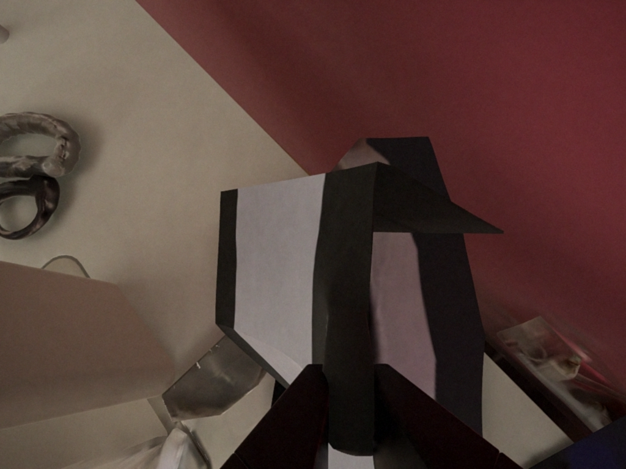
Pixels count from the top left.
How far should I advance the hand so its fingertips are level with the black scissors at (x=55, y=167)? Reply in plain English.
200 mm more.
Lateral shift needed to align the end effector with the black scissors at (x=55, y=167)? Reply in plain English.
Should be 174 mm left.
